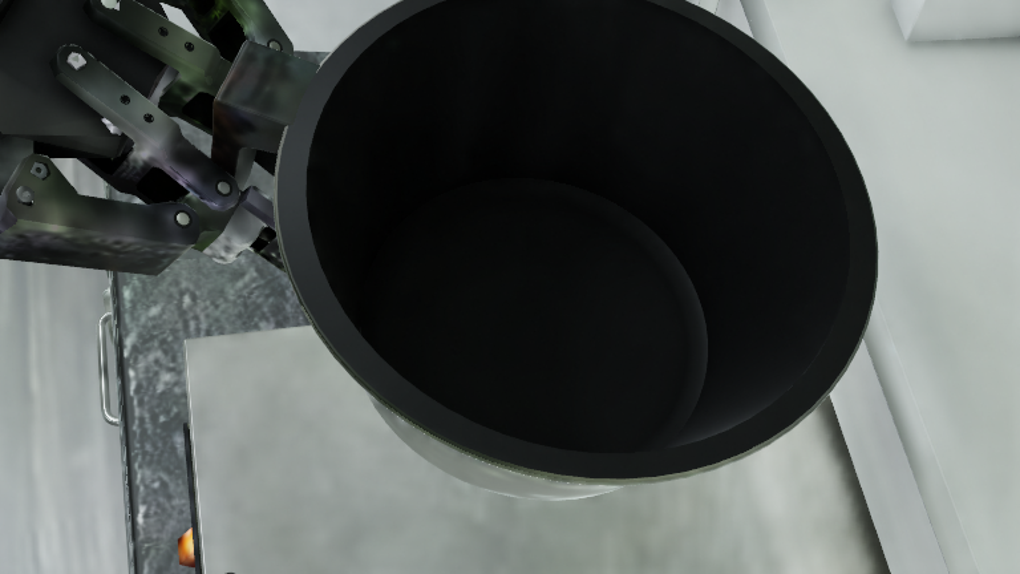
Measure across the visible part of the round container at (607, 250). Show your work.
True size ≈ 17.6 cm
Edges: (280, 250), (877, 250)
Apparent size = 877 - 280 = 597 px
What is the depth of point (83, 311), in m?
2.20
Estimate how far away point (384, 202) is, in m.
0.53
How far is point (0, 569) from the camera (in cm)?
198.0
